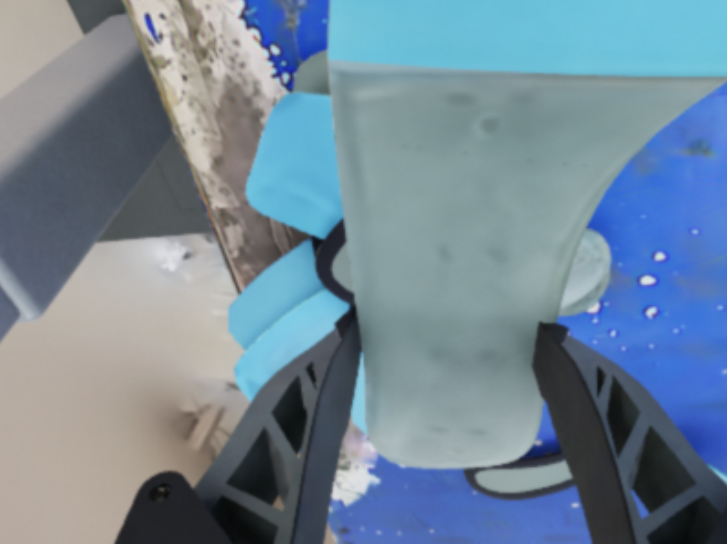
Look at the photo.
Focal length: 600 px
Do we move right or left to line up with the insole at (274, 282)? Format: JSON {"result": "left"}
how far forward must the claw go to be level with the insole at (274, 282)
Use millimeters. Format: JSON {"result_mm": 175}
